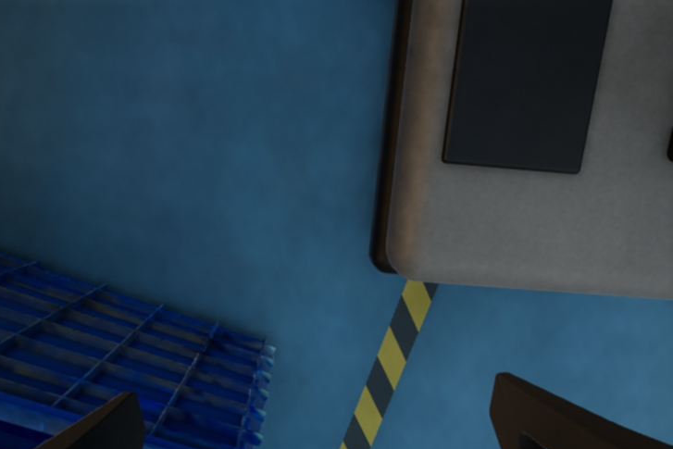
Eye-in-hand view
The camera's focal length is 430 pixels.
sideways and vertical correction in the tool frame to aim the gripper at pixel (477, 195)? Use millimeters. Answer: right 190; down 52
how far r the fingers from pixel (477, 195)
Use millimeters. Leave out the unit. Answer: 412
